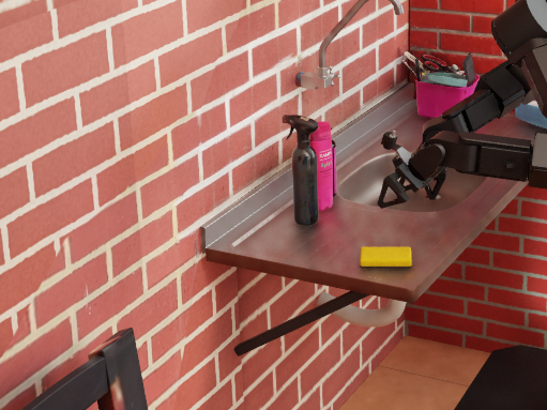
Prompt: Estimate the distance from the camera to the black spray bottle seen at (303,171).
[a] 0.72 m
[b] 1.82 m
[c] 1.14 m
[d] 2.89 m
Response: d

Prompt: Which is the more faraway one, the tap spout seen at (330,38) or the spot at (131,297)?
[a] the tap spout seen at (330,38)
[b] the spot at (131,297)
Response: a

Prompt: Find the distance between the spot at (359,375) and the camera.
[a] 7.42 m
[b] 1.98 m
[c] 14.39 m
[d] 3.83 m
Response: d

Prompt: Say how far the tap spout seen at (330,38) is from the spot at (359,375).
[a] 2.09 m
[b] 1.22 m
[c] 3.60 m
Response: b

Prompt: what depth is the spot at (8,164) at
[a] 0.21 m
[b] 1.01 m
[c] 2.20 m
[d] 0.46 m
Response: c

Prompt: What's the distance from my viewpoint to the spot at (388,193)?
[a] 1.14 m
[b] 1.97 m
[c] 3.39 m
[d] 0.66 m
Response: c

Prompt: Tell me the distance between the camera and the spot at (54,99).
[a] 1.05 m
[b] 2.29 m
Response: b

